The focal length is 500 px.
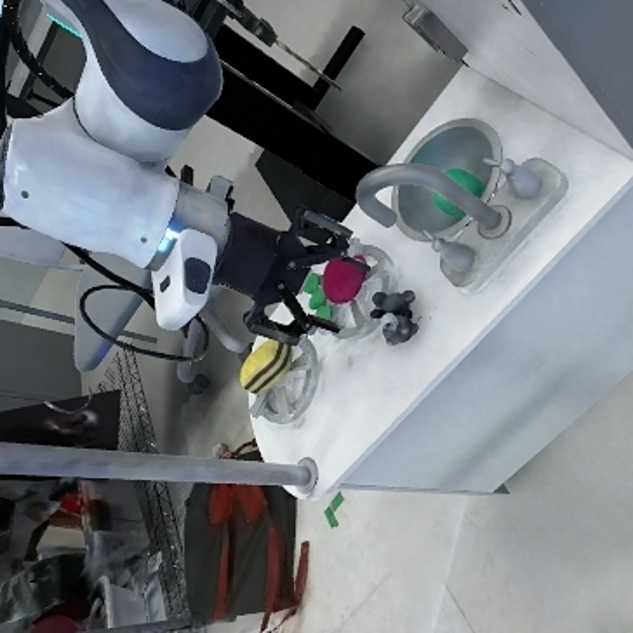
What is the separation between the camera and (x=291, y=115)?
867 millimetres

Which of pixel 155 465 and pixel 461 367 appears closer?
pixel 155 465

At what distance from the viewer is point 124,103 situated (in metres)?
0.392

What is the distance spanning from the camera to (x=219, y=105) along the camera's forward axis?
81.5 centimetres

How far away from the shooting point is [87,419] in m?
1.788

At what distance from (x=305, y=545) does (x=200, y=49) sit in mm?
1149

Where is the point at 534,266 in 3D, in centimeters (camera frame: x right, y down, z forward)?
(21.9, -5.0, 48.7)

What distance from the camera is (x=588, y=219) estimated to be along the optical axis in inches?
17.95

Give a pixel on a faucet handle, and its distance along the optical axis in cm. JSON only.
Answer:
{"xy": [459, 261], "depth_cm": 51.8}

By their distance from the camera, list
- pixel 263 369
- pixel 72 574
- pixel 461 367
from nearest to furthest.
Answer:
1. pixel 461 367
2. pixel 263 369
3. pixel 72 574

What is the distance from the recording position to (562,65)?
34.2cm

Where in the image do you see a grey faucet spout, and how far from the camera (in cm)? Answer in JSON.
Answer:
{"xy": [419, 171], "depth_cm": 43.7}

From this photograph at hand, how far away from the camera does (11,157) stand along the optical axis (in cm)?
37.8

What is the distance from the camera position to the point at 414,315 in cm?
59.1

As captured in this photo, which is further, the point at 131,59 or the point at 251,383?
the point at 251,383

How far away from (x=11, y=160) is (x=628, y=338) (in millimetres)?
726

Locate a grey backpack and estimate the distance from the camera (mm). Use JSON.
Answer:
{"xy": [239, 571], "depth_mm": 1302}

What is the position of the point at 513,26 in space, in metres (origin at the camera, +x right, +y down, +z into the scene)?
(0.144, -0.210, 0.344)

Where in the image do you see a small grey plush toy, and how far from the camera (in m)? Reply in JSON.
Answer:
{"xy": [399, 327], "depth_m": 0.570}

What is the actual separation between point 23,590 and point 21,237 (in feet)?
3.285

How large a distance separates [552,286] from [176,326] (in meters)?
0.381
